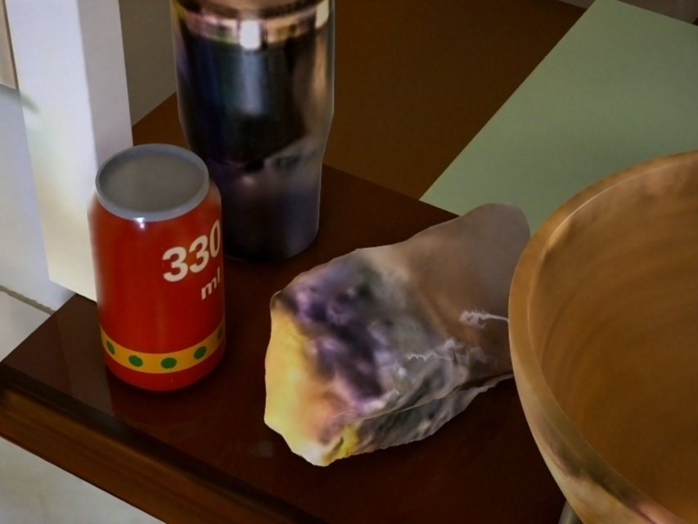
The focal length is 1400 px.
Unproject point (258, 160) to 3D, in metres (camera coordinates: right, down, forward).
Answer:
(-0.049, -0.055, 0.761)

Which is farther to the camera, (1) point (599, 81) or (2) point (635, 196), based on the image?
(1) point (599, 81)

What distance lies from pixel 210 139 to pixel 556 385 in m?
0.237

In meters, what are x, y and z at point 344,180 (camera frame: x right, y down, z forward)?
(-0.003, -0.051, 0.885)

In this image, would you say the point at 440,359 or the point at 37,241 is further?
the point at 37,241

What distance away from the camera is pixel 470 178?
3.783 ft

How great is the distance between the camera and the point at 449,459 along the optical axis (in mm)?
710

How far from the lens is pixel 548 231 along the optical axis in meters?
0.641

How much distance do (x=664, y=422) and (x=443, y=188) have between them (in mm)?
468

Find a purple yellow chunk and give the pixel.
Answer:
[414, 370]

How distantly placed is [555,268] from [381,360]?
0.093m

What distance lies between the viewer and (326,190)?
0.876 m

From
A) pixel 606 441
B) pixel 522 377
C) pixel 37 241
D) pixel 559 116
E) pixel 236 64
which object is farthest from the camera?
pixel 559 116

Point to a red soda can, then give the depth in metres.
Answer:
(159, 301), 0.691 metres

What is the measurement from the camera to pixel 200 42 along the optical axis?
2.360 feet

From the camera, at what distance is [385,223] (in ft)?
2.797

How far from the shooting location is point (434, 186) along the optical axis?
1145 millimetres

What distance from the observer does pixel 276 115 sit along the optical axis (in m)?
0.744
